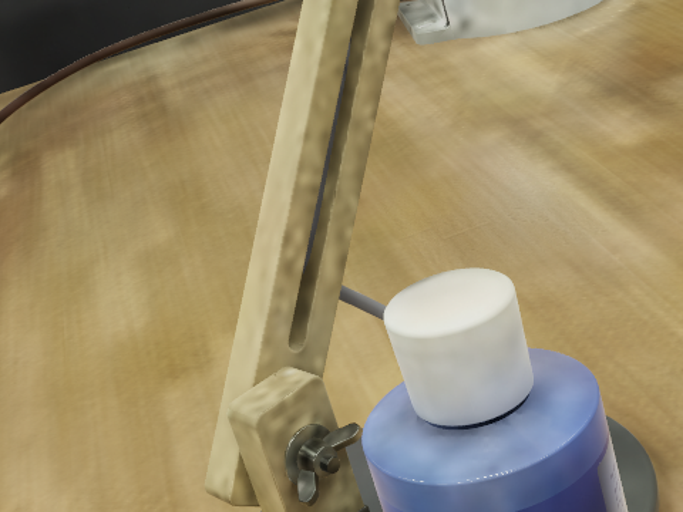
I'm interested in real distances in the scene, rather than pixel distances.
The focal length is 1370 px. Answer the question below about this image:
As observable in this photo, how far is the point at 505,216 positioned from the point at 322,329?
28.8 cm

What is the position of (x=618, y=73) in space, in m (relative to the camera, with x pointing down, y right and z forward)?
(-0.116, 0.176, 0.870)

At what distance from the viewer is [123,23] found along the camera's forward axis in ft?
6.22

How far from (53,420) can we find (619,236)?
0.28m

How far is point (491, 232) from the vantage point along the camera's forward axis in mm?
704

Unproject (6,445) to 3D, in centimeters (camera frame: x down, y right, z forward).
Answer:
(8.9, -15.6, 64.0)

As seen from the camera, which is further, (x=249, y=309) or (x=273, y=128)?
(x=273, y=128)

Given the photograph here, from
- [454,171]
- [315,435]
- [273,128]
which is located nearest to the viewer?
[315,435]

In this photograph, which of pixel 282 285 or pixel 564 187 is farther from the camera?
pixel 564 187

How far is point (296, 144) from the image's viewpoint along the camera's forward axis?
0.43 m

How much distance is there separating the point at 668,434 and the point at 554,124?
34.9cm

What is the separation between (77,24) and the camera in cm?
188.1

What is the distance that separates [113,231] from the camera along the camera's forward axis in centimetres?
86.5

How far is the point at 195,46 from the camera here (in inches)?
49.23

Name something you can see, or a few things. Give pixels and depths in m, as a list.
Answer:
- desk lamp [339, 96]: 0.447 m

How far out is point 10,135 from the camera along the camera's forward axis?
45.06 inches

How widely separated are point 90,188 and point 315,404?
1.838ft

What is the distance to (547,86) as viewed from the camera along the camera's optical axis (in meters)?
0.89
